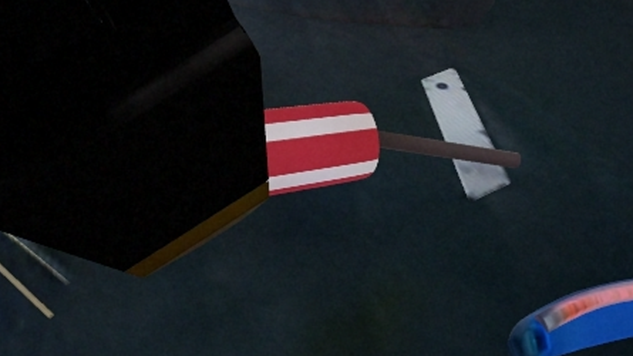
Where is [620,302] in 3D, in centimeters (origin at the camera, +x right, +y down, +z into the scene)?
(8.6, 3.5, 18.7)

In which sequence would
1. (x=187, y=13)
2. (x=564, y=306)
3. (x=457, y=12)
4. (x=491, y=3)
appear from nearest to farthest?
(x=187, y=13)
(x=564, y=306)
(x=457, y=12)
(x=491, y=3)

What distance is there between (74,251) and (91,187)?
1.6 centimetres

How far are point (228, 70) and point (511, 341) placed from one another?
0.11 m

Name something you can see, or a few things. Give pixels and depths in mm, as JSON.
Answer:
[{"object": "silver utility blade", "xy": [455, 128], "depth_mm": 265}, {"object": "flag handled screwdriver", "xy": [339, 130], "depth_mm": 185}]

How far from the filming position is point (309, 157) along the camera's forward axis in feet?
0.59

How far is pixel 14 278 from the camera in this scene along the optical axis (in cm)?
20.2

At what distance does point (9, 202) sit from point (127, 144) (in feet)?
0.07

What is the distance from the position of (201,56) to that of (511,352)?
0.402ft

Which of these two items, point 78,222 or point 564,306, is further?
point 564,306

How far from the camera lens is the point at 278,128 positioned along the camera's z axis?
7.03 inches

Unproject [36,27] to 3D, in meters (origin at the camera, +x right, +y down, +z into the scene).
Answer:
(-0.040, -0.021, 0.090)

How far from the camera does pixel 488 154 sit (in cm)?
20.9

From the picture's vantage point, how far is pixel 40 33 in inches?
3.59

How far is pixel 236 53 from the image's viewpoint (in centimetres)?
11.7

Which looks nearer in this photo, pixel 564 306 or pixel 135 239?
pixel 135 239

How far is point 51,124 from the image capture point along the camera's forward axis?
0.383ft

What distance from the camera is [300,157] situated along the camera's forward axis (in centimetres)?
18.0
